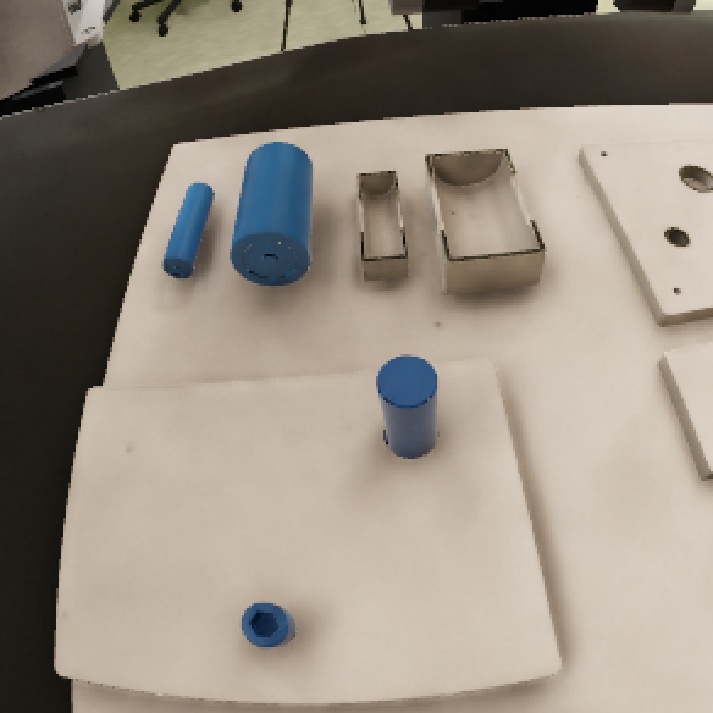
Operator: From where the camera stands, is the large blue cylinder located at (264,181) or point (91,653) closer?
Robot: The large blue cylinder located at (264,181) and point (91,653) differ in depth, and the closer of them is point (91,653).
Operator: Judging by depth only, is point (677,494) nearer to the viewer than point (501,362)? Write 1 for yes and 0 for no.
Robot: 1
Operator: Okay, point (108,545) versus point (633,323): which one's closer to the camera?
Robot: Looking at point (108,545) and point (633,323), the camera sits closer to point (108,545).
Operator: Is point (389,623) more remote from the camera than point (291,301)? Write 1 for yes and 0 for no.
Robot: 0
